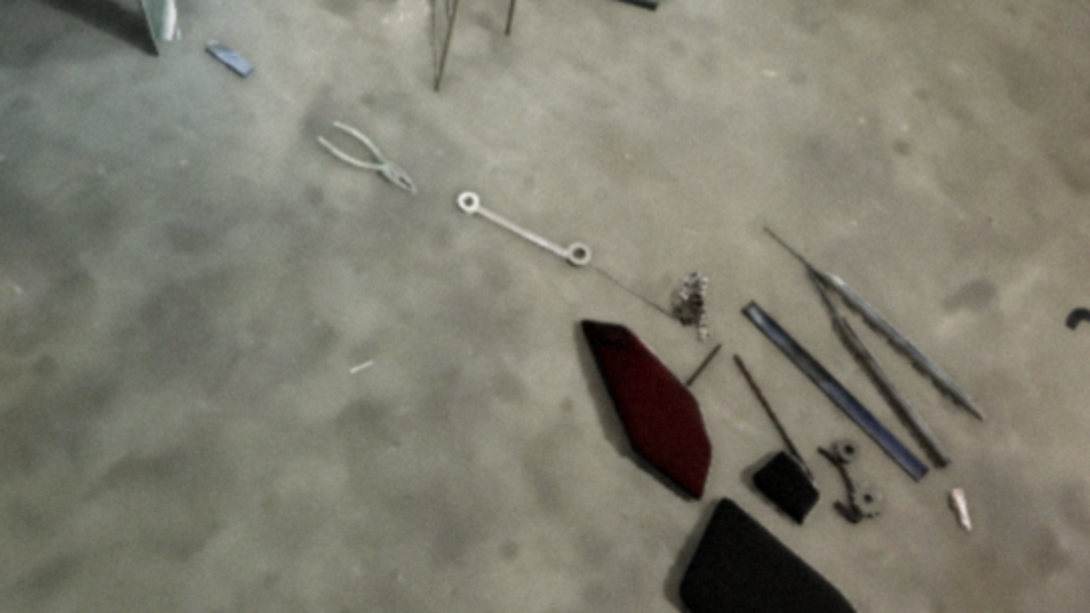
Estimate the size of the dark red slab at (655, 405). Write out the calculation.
Physical span ≈ 26.8 cm
Endpoints: (620, 324), (697, 500)
Span in pixels = sqrt((697 - 620)^2 + (500 - 324)^2) = 192 px
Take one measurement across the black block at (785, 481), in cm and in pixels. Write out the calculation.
Physical span ≈ 8.9 cm
Endpoints: (765, 464), (815, 507)
Span in pixels = sqrt((815 - 765)^2 + (507 - 464)^2) = 66 px
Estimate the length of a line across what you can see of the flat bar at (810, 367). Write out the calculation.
Physical span ≈ 34.6 cm
Endpoints: (745, 304), (923, 476)
Span in pixels = sqrt((923 - 745)^2 + (476 - 304)^2) = 248 px
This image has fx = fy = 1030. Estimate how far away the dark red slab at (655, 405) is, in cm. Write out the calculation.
Depth = focal length * physical span / span in pixels = 1030 * 26.8 / 192 = 143.8 cm
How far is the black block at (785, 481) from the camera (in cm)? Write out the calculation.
Depth = focal length * physical span / span in pixels = 1030 * 8.9 / 66 = 138.9 cm
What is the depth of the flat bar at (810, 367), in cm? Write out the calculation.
Depth = focal length * physical span / span in pixels = 1030 * 34.6 / 248 = 143.7 cm
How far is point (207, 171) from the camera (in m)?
1.526
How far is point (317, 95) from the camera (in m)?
1.605
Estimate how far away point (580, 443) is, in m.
1.425
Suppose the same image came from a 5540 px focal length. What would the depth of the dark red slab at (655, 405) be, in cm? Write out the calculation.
Depth = focal length * physical span / span in pixels = 5540 * 26.8 / 192 = 773.3 cm
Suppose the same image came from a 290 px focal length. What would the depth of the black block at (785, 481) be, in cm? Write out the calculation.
Depth = focal length * physical span / span in pixels = 290 * 8.9 / 66 = 39.1 cm
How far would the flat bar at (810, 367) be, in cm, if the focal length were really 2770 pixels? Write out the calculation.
Depth = focal length * physical span / span in pixels = 2770 * 34.6 / 248 = 386.5 cm
